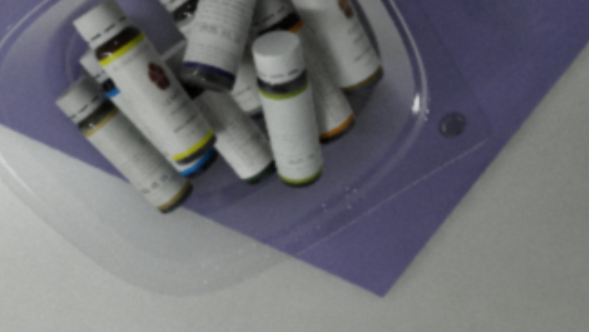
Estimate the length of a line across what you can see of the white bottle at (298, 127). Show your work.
Physical size ≈ 2.3 cm
Endpoints: (268, 133), (316, 125)
Size in the image = sqrt((316 - 268)^2 + (133 - 125)^2) = 49 px
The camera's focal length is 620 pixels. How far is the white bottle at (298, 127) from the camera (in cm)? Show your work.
Distance from the camera = focal length * physical size / size in the image = 620 * 2.3 / 49 = 29.1 cm
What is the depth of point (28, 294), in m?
0.383
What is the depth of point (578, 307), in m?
0.427
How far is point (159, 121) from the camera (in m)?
0.283
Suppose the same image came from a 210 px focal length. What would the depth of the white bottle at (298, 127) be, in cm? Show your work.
Distance from the camera = focal length * physical size / size in the image = 210 * 2.3 / 49 = 9.9 cm
